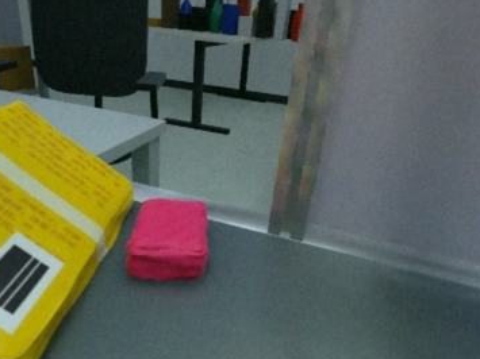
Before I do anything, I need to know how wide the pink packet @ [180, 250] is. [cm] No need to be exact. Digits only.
5
